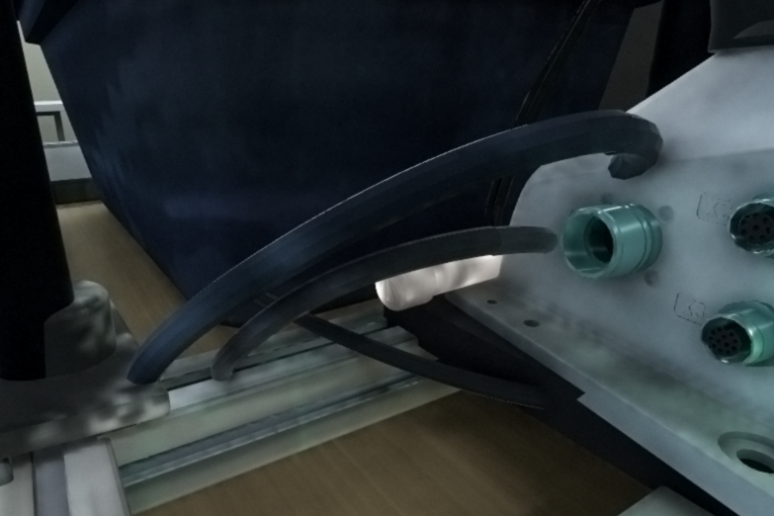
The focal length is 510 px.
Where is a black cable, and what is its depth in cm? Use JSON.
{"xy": [222, 368], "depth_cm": 18.2}
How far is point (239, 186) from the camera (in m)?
0.268
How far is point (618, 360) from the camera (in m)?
0.168
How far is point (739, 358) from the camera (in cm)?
13.3
